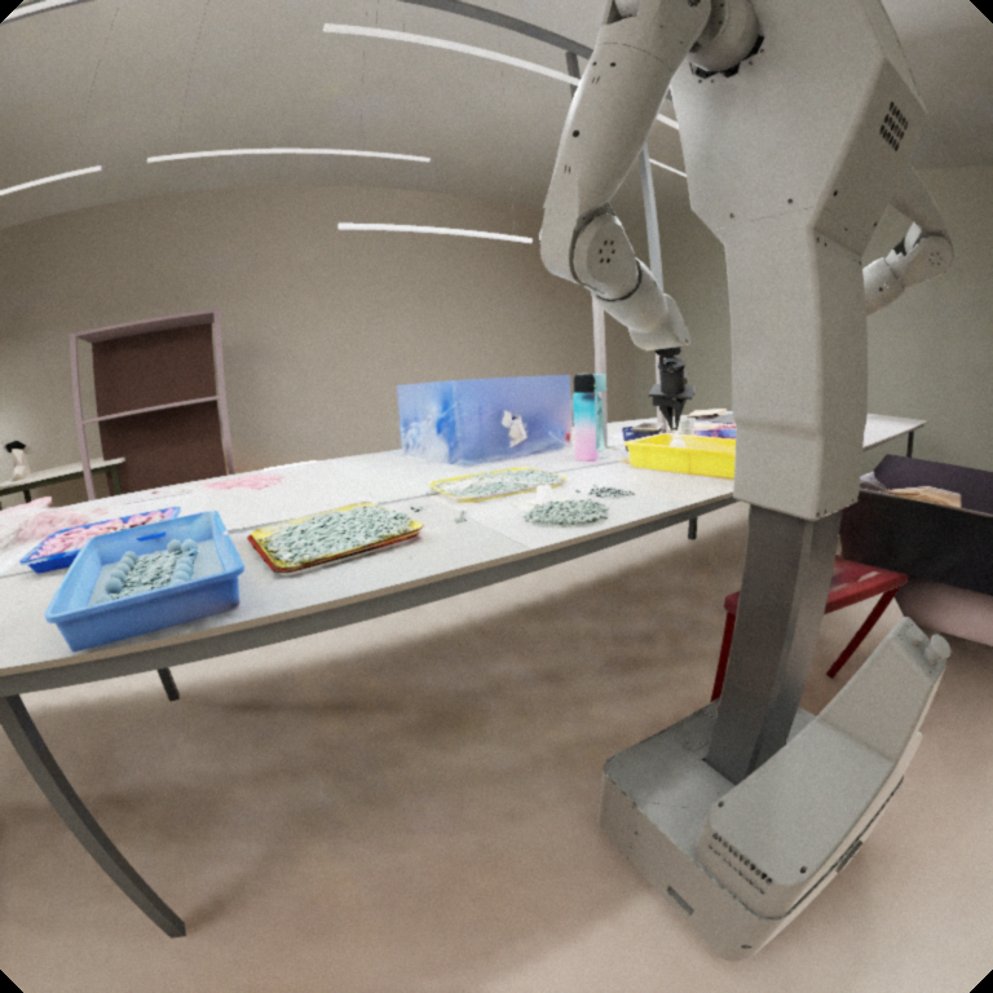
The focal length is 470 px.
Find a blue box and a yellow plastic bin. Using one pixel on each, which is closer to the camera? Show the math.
Blue box: pixel (521, 411), depth ≈ 140.9 cm
Yellow plastic bin: pixel (706, 460), depth ≈ 101.8 cm
Depths: 101.8 < 140.9
Closer: yellow plastic bin
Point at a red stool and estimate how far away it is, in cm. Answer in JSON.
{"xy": [841, 595], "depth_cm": 94.7}
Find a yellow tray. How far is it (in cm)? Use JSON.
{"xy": [264, 530], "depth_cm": 77.9}
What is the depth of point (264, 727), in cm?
126.8
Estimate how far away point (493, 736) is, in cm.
126.1
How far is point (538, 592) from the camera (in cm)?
219.0
